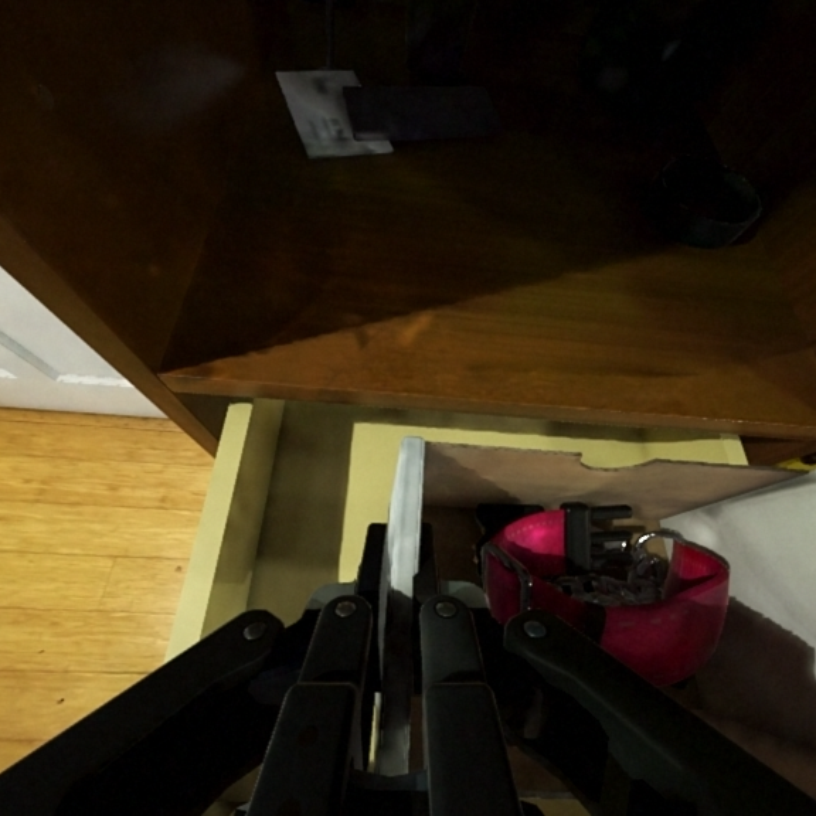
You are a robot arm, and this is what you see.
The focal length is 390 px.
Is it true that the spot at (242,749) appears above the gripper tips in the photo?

no

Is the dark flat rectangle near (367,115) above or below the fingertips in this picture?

above

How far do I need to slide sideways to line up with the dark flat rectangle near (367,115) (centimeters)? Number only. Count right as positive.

-2.4

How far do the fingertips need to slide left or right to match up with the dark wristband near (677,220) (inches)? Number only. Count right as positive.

6.4

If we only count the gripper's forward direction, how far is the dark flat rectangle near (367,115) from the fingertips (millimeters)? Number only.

165

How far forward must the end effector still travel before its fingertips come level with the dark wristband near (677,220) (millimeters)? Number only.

135

